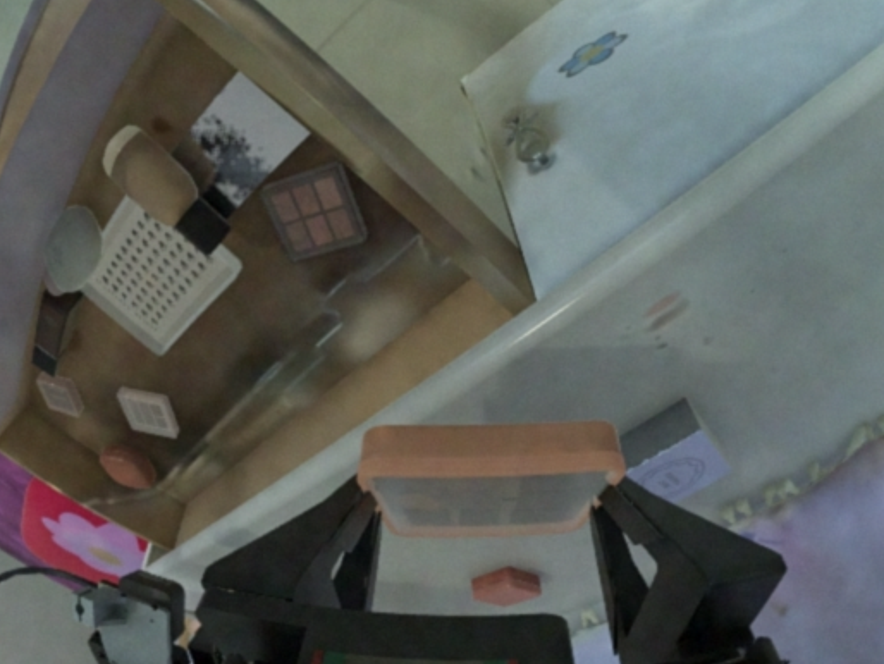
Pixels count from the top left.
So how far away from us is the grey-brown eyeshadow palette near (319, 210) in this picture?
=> Roughly 28.6 centimeters
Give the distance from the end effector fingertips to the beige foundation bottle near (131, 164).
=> Roughly 26.1 centimeters
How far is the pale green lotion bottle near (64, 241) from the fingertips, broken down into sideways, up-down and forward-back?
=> Left: 30.4 centimeters, up: 6.9 centimeters and forward: 13.3 centimeters
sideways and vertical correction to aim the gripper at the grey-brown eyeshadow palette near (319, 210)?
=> Left: 10.3 centimeters and up: 6.9 centimeters
